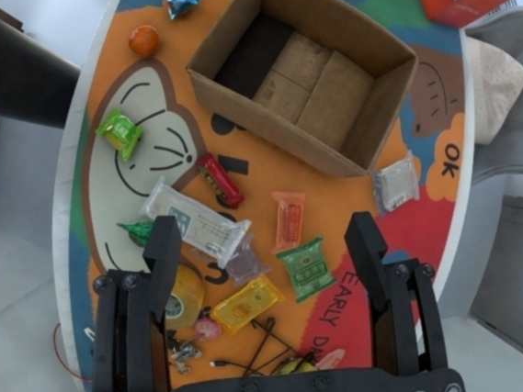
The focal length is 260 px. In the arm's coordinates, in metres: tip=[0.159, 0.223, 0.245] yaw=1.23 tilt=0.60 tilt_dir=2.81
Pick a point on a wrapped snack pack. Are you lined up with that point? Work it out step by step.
Wrapped snack pack: pixel (220, 241)
Spot straight below the gripper: (247, 185)
Offset right in the picture: about -0.030 m
Offset up in the picture: about -0.058 m
Picture right, in the arm's axes = (cos(yaw), sin(yaw)) = (cos(1.23), sin(1.23)) = (0.334, 0.942)
Picture up, in the arm's axes = (-sin(yaw), cos(yaw)) = (-0.942, 0.334)
Move = offset right * picture right + offset up * picture up = -0.030 * (0.334, 0.942) + (-0.058) * (-0.942, 0.334) = (0.045, -0.048) m
Goal = tip + move = (0.159, 0.223) + (0.045, -0.048) = (0.204, 0.175) m
Distance to move = sqrt(0.045^2 + (-0.048)^2) = 0.066 m
Lined up (within 0.02 m)? 0.066 >= 0.02, so no
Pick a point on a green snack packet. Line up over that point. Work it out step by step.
Green snack packet: pixel (314, 274)
Spot straight below the gripper: (247, 185)
Offset right in the picture: about 0.085 m
Offset up in the picture: about -0.111 m
Picture right, in the arm's axes = (cos(yaw), sin(yaw)) = (cos(1.23), sin(1.23)) = (0.334, 0.942)
Picture up, in the arm's axes = (-sin(yaw), cos(yaw)) = (-0.942, 0.334)
Move = offset right * picture right + offset up * picture up = 0.085 * (0.334, 0.942) + (-0.111) * (-0.942, 0.334) = (0.133, 0.043) m
Goal = tip + move = (0.159, 0.223) + (0.133, 0.043) = (0.292, 0.266) m
Distance to move = sqrt(0.133^2 + 0.043^2) = 0.140 m
Lined up to begin with (within 0.02 m)? 0.140 >= 0.02, so no
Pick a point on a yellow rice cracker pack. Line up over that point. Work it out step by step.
Yellow rice cracker pack: pixel (242, 307)
Spot straight below the gripper: (247, 185)
Offset right in the picture: about -0.006 m
Offset up in the picture: about -0.154 m
Picture right, in the arm's axes = (cos(yaw), sin(yaw)) = (cos(1.23), sin(1.23)) = (0.334, 0.942)
Picture up, in the arm's axes = (-sin(yaw), cos(yaw)) = (-0.942, 0.334)
Move = offset right * picture right + offset up * picture up = -0.006 * (0.334, 0.942) + (-0.154) * (-0.942, 0.334) = (0.143, -0.057) m
Goal = tip + move = (0.159, 0.223) + (0.143, -0.057) = (0.302, 0.166) m
Distance to move = sqrt(0.143^2 + (-0.057)^2) = 0.154 m
Lined up to begin with (within 0.02 m)? 0.154 >= 0.02, so no
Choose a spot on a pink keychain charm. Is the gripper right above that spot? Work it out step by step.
Pink keychain charm: pixel (207, 329)
Spot straight below the gripper: (247, 185)
Offset right in the picture: about -0.054 m
Offset up in the picture: about -0.207 m
Picture right, in the arm's axes = (cos(yaw), sin(yaw)) = (cos(1.23), sin(1.23)) = (0.334, 0.942)
Picture up, in the arm's axes = (-sin(yaw), cos(yaw)) = (-0.942, 0.334)
Move = offset right * picture right + offset up * picture up = -0.054 * (0.334, 0.942) + (-0.207) * (-0.942, 0.334) = (0.177, -0.120) m
Goal = tip + move = (0.159, 0.223) + (0.177, -0.120) = (0.336, 0.103) m
Distance to move = sqrt(0.177^2 + (-0.120)^2) = 0.214 m
Lined up (within 0.02 m)? 0.214 >= 0.02, so no
